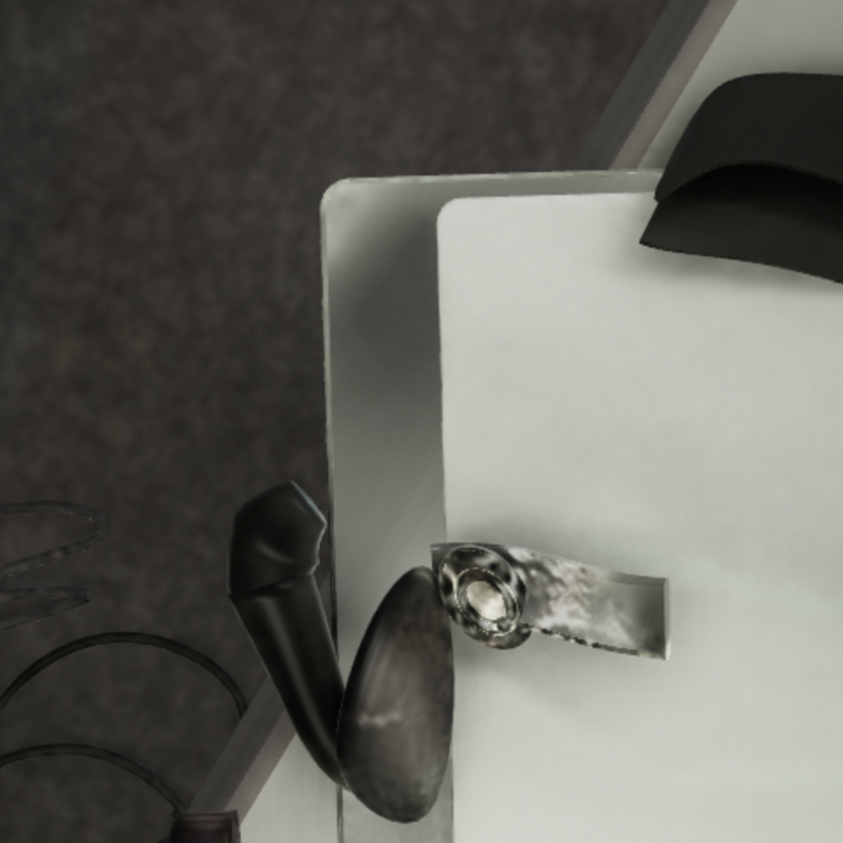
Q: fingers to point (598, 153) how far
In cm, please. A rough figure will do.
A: 8
